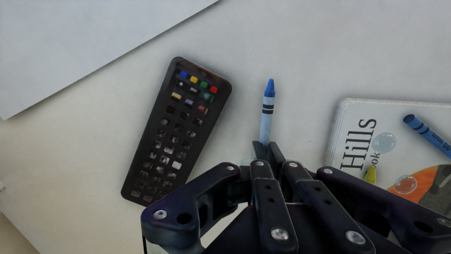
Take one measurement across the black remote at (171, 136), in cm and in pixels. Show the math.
Physical span: about 4.9 cm
Edges: (146, 124), (201, 152)
Span in the image = sqrt((201 - 146)^2 + (152 - 124)^2) = 62 px
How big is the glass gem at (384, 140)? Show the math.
Physical span: about 1.7 cm
Edges: (384, 132), (384, 153)
Span in the image = 153 - 132 = 21 px
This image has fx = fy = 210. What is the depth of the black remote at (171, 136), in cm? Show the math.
Distance from the camera = focal length * physical span / span in the image = 210 * 4.9 / 62 = 16.6 cm
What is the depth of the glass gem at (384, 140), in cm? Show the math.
Distance from the camera = focal length * physical span / span in the image = 210 * 1.7 / 21 = 17.0 cm
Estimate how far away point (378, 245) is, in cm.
7.6
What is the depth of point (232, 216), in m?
0.22
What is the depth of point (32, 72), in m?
0.17
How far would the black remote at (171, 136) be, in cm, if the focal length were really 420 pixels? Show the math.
Distance from the camera = focal length * physical span / span in the image = 420 * 4.9 / 62 = 33.2 cm
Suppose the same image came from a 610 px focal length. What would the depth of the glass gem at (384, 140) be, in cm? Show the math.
Distance from the camera = focal length * physical span / span in the image = 610 * 1.7 / 21 = 49.4 cm
